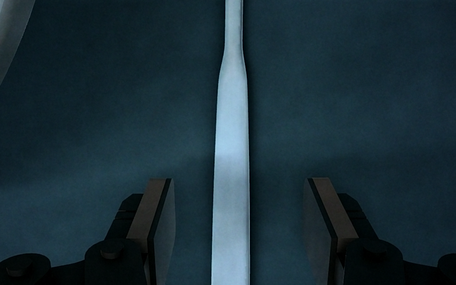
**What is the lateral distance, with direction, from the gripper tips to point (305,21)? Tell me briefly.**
Best guess: 0.02 metres to the right.

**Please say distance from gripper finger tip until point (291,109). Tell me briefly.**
0.04 metres in a straight line.

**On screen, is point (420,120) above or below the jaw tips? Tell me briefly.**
In the image, point (420,120) is above the jaw tips.

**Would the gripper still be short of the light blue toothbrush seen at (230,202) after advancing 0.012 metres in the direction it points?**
yes

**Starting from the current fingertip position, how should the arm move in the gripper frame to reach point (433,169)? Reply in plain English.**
0.07 metres to the right, 0.00 metres up and 0.02 metres forward in the hand's frame.

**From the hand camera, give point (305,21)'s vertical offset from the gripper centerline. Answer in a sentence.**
I'd say 0.05 metres up.

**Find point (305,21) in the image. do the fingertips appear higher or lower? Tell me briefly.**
The fingertips are lower in the image.

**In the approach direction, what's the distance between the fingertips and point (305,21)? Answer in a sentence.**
I'd say 0.03 metres.

